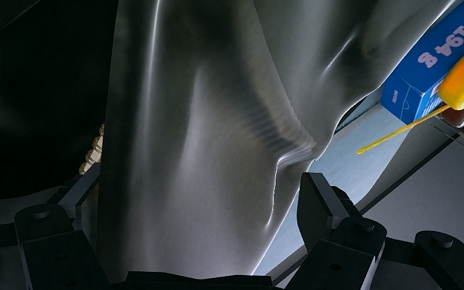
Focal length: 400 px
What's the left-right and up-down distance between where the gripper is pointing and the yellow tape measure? 25.2cm to the right and 0.0cm up in the end effector's frame.
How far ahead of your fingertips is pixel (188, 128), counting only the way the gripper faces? Still 2.6cm.
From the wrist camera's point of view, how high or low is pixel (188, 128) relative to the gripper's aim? Jog 1.7cm up.
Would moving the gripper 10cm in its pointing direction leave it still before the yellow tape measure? Yep.
